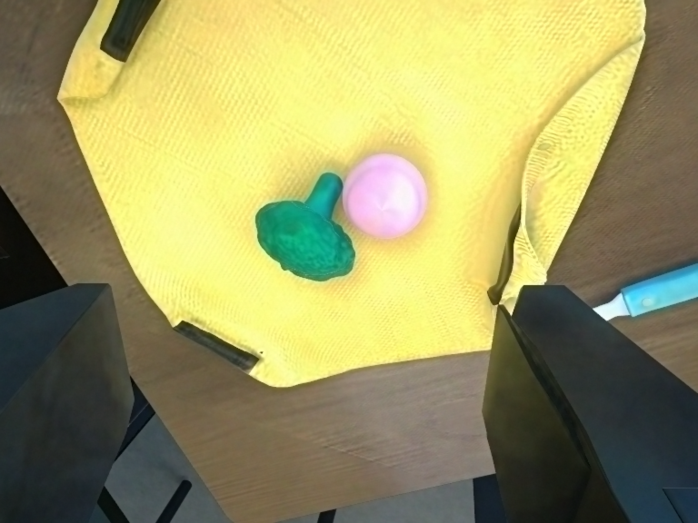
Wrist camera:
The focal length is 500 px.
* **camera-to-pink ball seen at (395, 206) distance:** 233 millimeters.
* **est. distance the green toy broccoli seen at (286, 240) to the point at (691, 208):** 198 millimeters.
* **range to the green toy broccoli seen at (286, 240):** 237 millimeters.
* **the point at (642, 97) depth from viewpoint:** 234 millimeters.
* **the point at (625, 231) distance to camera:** 257 millimeters.
